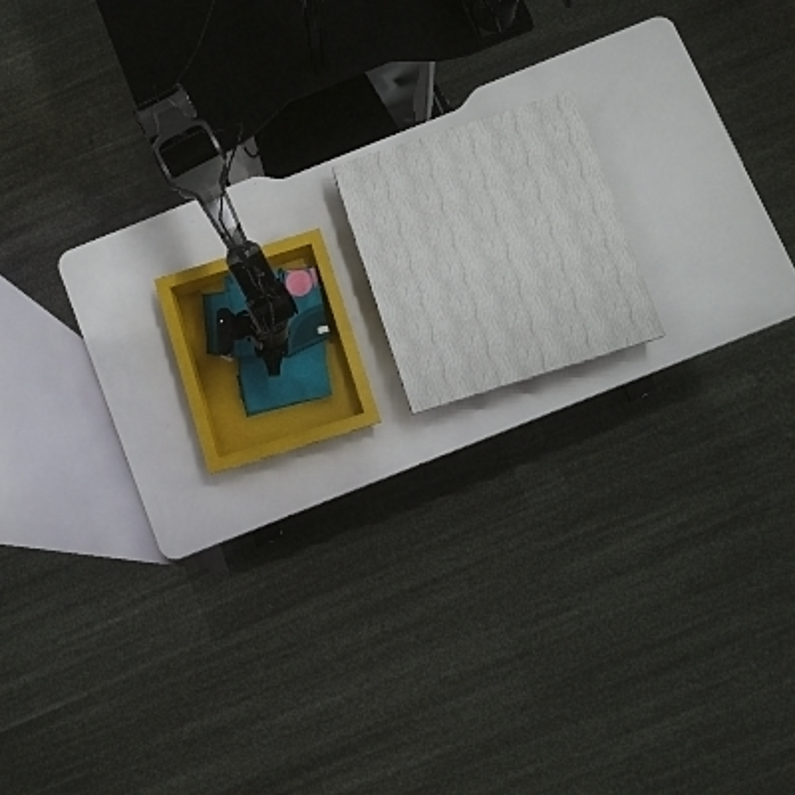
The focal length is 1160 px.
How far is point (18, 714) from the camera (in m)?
2.718
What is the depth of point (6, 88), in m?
2.999
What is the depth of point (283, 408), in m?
2.025
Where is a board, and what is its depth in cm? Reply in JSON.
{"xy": [517, 215], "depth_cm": 194.7}
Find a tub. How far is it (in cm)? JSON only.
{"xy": [237, 432], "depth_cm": 202.5}
